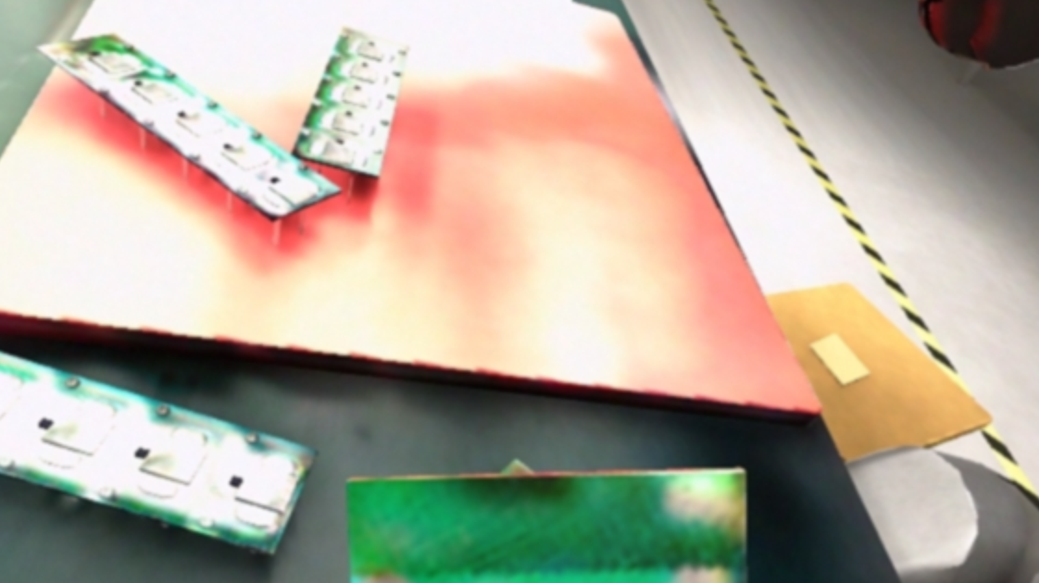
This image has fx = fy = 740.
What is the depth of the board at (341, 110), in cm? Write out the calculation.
Real size ≈ 4.2 cm
Endpoints: (313, 99), (390, 130)
Size in pixels = sqrt((390 - 313)^2 + (130 - 99)^2) = 83 px
Depth = focal length * real size / size in pixels = 740 * 4.2 / 83 = 37.4 cm
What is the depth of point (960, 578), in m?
0.38
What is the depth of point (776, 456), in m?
0.35
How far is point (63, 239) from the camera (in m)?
0.30
